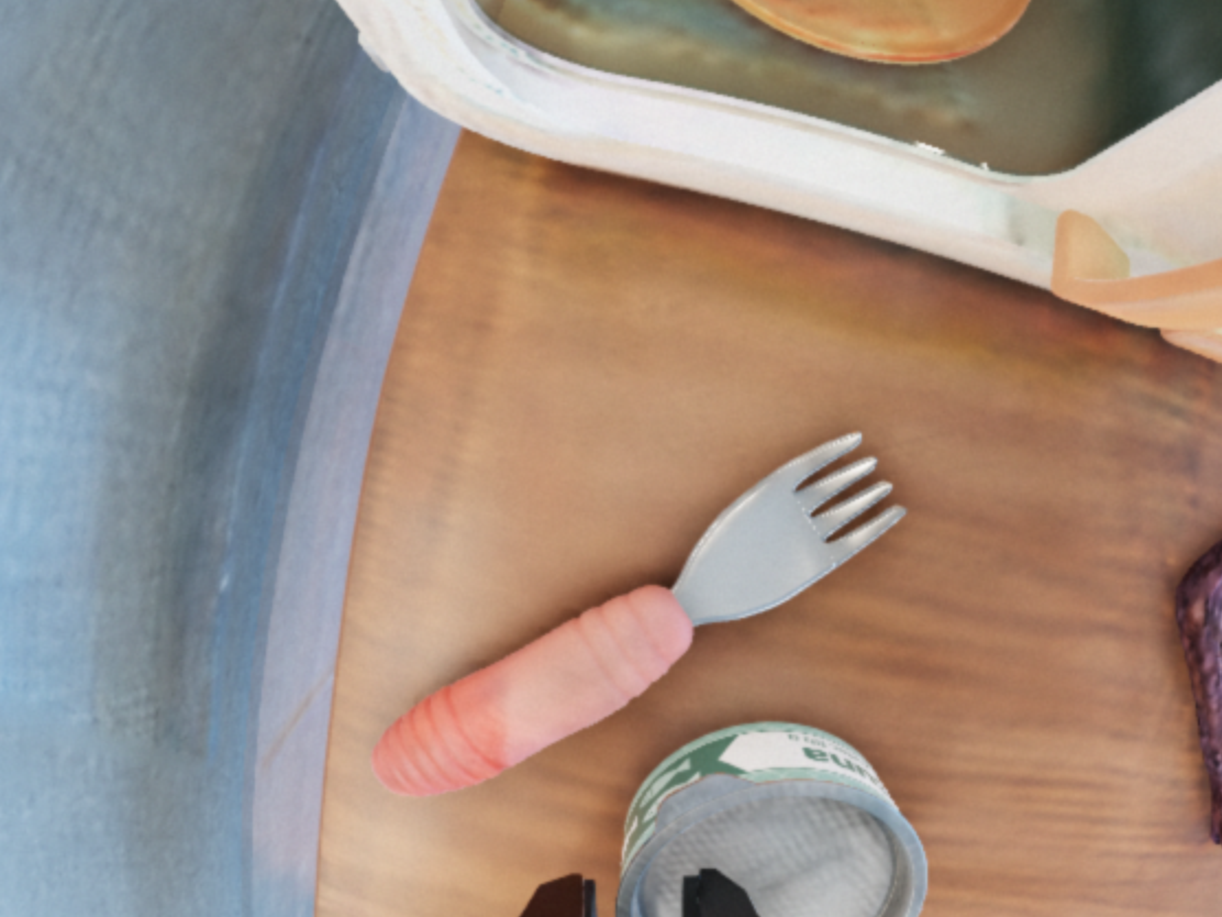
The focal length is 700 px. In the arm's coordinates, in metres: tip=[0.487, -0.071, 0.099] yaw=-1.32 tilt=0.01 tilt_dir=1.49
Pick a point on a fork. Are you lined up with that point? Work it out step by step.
Fork: at (418, 753)
Where the gripper would land: (639, 897)
Offset right in the image ≈ -0.046 m
Offset up in the image ≈ 0.031 m
Image right, in the arm's axes = (cos(yaw), sin(yaw)) = (cos(-1.32), sin(-1.32)) = (0.248, -0.969)
Image up, in the arm's axes = (-sin(yaw), cos(yaw)) = (0.969, 0.248)
Move = offset right * image right + offset up * image up = -0.046 * (0.248, -0.969) + 0.031 * (0.969, 0.248) = (0.019, 0.052) m
Goal = tip + move = (0.487, -0.071) + (0.019, 0.052) = (0.506, -0.019) m
Length of the move = sqrt(0.019^2 + 0.052^2) = 0.055 m
Lined up (within 0.02 m)? 0.055 >= 0.02, so no
